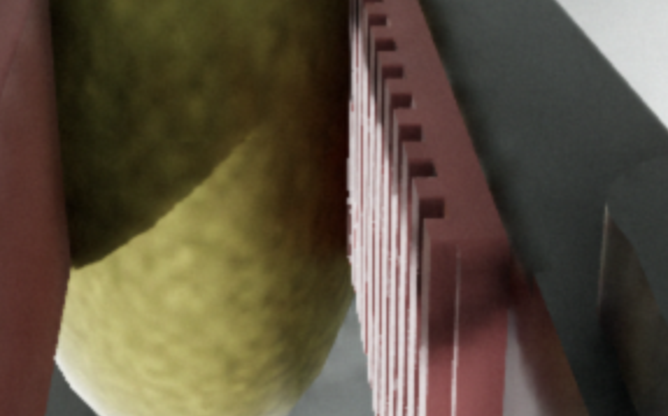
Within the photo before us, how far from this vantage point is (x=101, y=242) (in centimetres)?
10.3

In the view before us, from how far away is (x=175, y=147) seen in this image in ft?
0.321

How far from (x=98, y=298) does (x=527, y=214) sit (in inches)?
1.97

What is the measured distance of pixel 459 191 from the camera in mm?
66

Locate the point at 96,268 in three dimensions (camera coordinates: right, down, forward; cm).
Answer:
(-1.5, 0.4, 10.5)

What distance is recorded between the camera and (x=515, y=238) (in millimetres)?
61

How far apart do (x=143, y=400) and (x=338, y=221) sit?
0.019m

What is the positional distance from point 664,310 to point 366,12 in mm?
47

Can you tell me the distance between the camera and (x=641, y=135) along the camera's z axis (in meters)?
0.069

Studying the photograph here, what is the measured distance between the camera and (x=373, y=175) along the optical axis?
0.087 meters

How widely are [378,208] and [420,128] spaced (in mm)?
12

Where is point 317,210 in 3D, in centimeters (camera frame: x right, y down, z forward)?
(-0.1, 0.0, 10.4)

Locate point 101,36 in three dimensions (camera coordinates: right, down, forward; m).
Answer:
(-0.014, -0.010, 0.097)

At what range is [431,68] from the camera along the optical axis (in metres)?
0.080

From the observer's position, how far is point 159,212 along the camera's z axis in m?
0.100

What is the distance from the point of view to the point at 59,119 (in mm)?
102

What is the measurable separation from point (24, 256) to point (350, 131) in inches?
1.09
